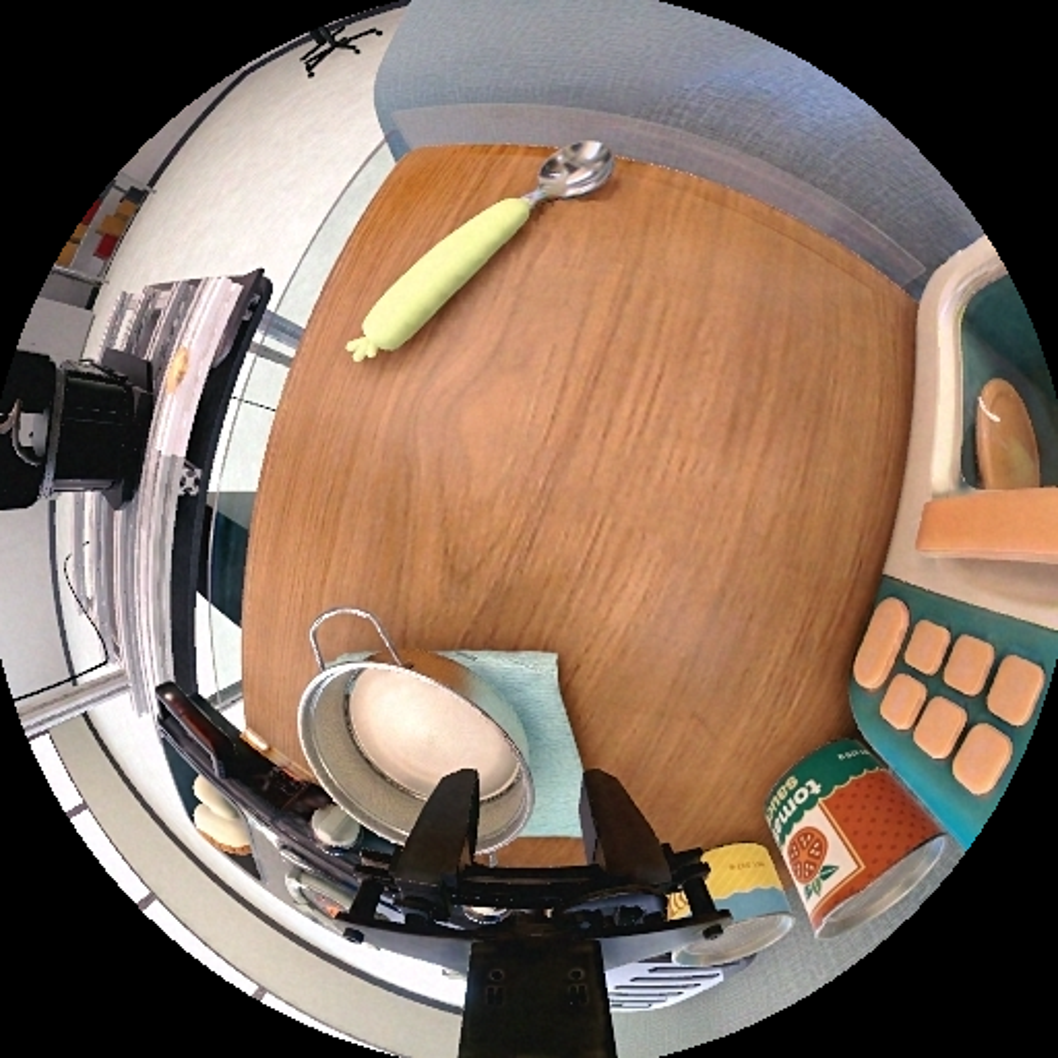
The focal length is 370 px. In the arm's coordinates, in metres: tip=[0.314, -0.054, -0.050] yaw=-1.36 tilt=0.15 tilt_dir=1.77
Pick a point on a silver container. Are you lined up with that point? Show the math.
Silver container: at (387, 765)
Going straight down, the gripper lands at: (539, 752)
Gap right in the picture ~ -0.074 m
Gap up in the picture ~ -0.024 m
Picture right, in the arm's axes = (cos(yaw), sin(yaw)) = (cos(-1.36), sin(-1.36)) = (0.209, -0.978)
Picture up, in the arm's axes = (-sin(yaw), cos(yaw)) = (0.978, 0.209)
Move = gap right * picture right + gap up * picture up = -0.074 * (0.209, -0.978) + (-0.024) * (0.978, 0.209) = (-0.039, 0.067) m
New position = tip + move = (0.314, -0.054) + (-0.039, 0.067) = (0.275, 0.013) m
Distance to move = sqrt((-0.039)**2 + 0.067**2) = 0.078 m
Lined up (within 0.02 m)? 0.078 >= 0.02, so no
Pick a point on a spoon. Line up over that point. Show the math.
Spoon: at (416, 300)
Going straight down, the gripper lands at: (539, 752)
Gap right in the picture ~ -0.047 m
Gap up in the picture ~ 0.181 m
Picture right, in the arm's axes = (cos(yaw), sin(yaw)) = (cos(-1.36), sin(-1.36)) = (0.209, -0.978)
Picture up, in the arm's axes = (-sin(yaw), cos(yaw)) = (0.978, 0.209)
Move = gap right * picture right + gap up * picture up = -0.047 * (0.209, -0.978) + 0.181 * (0.978, 0.209) = (0.167, 0.084) m
New position = tip + move = (0.314, -0.054) + (0.167, 0.084) = (0.481, 0.030) m
Distance to move = sqrt(0.167**2 + 0.084**2) = 0.187 m
Lined up already (within 0.02 m)? 0.187 >= 0.02, so no
